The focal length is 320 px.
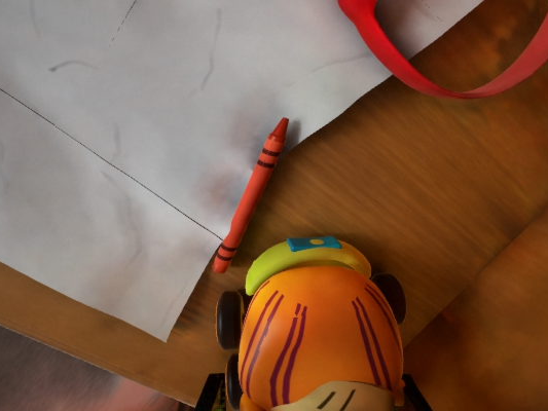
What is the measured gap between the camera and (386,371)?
12.8cm

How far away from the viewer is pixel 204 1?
12.1 centimetres

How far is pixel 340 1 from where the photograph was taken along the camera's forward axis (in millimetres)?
118

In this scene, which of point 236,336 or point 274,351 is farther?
point 236,336

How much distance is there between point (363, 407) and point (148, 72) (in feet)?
0.521

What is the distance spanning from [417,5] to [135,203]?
0.477 ft

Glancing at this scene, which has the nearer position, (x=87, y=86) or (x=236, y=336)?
(x=87, y=86)

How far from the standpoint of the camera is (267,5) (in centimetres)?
12.1

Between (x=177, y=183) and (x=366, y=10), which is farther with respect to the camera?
(x=177, y=183)

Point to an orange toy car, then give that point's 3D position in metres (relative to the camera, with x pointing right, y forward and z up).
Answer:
[323,357], at (0.019, 0.124, -0.059)

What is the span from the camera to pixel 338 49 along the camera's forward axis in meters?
0.127

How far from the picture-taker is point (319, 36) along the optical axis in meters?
0.126

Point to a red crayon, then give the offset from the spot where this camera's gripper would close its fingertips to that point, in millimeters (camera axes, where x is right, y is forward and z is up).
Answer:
[274, 150], offset (-17, -19, 111)

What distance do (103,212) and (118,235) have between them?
0.013 meters

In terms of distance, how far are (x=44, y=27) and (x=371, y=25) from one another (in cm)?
12.0

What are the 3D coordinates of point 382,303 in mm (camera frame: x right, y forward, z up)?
(47, 134, -42)

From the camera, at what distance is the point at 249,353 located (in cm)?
13.0

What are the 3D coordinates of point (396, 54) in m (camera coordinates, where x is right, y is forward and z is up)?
(0.044, 0.113, 0.054)

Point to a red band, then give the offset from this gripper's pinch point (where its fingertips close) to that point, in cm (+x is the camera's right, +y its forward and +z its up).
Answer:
(360, 9), offset (1.3, -5.0, 15.6)

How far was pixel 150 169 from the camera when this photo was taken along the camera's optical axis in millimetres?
145
